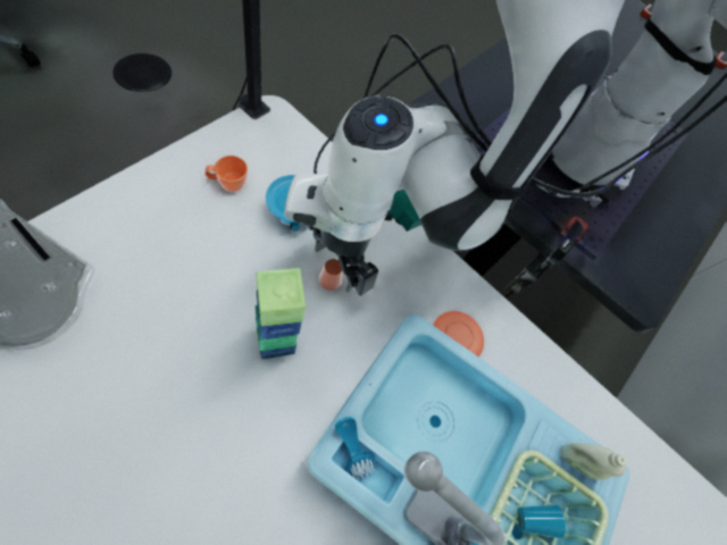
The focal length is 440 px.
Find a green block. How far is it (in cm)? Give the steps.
Position in the image: (272, 286)
Opposite edges: (258, 299), (304, 294)
Size in pixels = √((304 − 258)² + (299 − 294)²) = 46 px
Real size ≈ 5.5 cm
Distance = focal length × real size ÷ size in pixels = 440 × 5.5 ÷ 46 = 52.6 cm
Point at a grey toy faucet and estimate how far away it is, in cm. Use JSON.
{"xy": [448, 522], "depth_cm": 53.4}
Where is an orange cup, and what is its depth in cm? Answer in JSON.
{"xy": [331, 271], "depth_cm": 72.8}
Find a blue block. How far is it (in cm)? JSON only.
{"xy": [265, 330], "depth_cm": 57.6}
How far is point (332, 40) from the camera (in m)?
2.037
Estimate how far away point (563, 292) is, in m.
1.419
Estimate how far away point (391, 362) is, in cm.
63.3
